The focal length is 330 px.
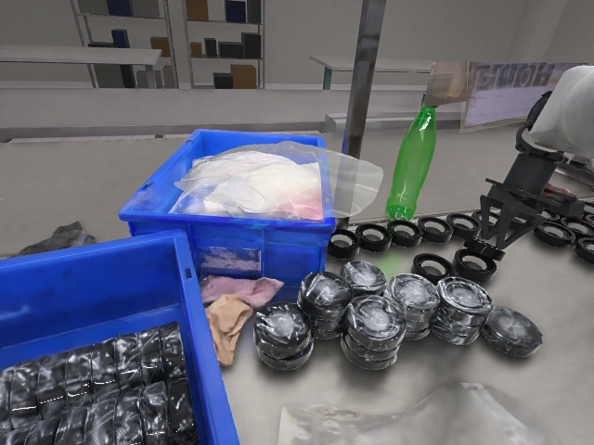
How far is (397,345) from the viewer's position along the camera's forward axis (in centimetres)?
41.3

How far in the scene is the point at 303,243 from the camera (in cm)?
48.7

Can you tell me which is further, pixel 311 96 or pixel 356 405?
pixel 311 96

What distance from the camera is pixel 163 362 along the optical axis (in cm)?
36.6

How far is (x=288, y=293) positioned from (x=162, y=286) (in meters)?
0.19

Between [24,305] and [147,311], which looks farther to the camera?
[147,311]

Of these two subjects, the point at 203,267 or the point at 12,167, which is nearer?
the point at 203,267

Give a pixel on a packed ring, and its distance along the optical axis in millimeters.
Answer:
[126,372], 335 millimeters

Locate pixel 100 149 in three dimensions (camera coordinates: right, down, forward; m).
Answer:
(-0.587, -0.218, 0.977)

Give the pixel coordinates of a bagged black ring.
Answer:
(277, 336)

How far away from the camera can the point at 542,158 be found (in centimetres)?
50.4

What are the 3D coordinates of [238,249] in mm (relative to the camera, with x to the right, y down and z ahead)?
(-91, 42, 505)

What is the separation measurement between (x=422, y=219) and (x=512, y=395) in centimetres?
37.7

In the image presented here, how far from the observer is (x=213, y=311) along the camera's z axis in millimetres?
451

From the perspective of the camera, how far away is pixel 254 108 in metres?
1.47

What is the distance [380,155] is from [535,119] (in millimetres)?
583

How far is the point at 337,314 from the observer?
0.44m

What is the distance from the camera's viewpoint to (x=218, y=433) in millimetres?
242

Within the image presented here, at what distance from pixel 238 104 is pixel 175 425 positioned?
1422 millimetres
